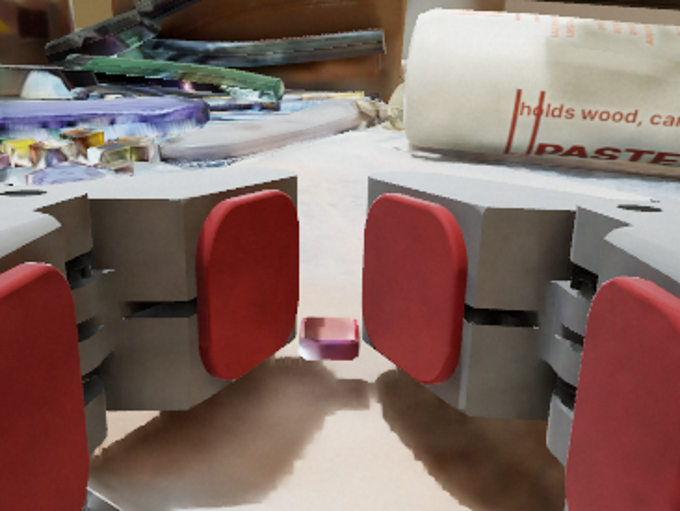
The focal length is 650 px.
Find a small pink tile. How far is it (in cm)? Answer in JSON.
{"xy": [318, 339], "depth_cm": 13.2}
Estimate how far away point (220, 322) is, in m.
0.10
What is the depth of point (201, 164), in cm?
28.6
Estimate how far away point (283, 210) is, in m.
0.12
